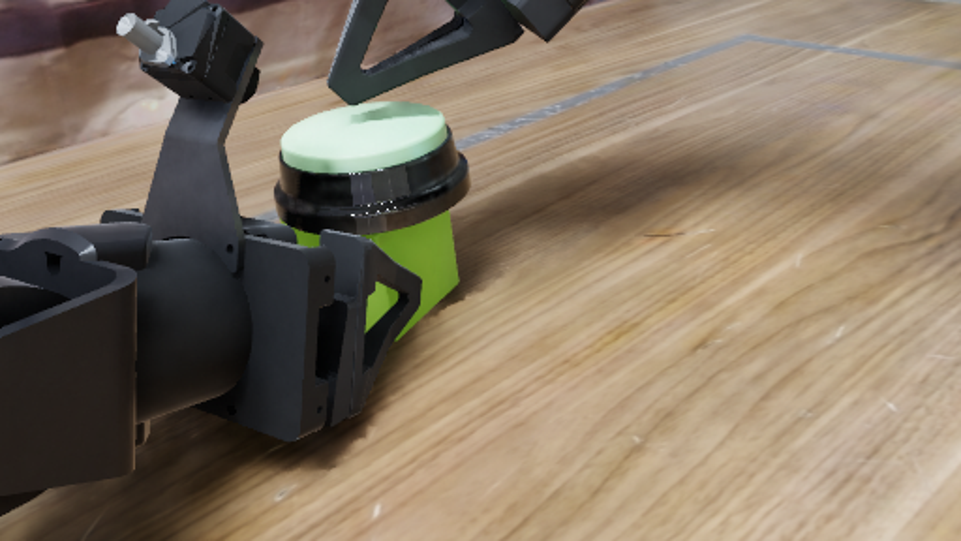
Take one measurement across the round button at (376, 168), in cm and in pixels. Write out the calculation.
True size ~ 8.0 cm
Edges: (280, 168), (468, 168)
Size in the image = 468 - 280 = 188 px
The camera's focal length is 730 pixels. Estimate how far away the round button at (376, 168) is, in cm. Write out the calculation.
Depth = focal length * true size / size in the image = 730 * 8.0 / 188 = 31.1 cm
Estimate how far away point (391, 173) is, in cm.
29.3
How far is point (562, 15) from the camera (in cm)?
26.6
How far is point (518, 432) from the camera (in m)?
0.269
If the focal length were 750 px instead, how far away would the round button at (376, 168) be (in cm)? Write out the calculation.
Depth = focal length * true size / size in the image = 750 * 8.0 / 188 = 31.9 cm
